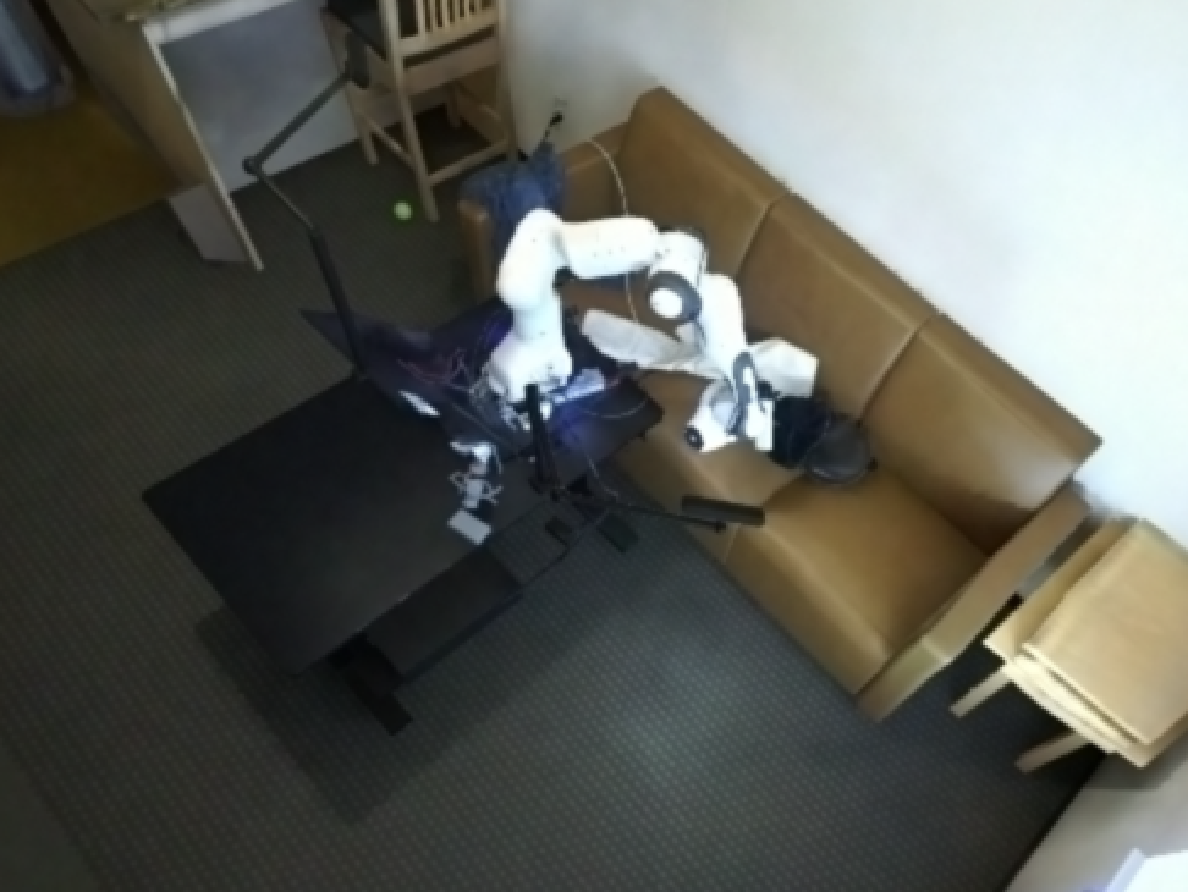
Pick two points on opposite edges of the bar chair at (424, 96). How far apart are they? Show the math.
True span ≈ 64.8 cm
Edge pixels: (347, 103), (510, 90)
Span in the image = √((510 − 347)² + (103 − 90)²) = 164 px
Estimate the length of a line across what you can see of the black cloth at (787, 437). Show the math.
True span ≈ 23.6 cm
Edge pixels: (771, 459), (816, 398)
Span in the image = √((816 − 771)² + (459 − 398)²) = 76 px
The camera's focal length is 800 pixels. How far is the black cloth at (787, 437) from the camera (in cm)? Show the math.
Distance from the camera = focal length × true span ÷ span in the image = 800 × 23.6 ÷ 76 = 248.4 cm
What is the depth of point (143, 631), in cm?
237.0
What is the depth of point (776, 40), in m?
2.141
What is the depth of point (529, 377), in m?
1.957
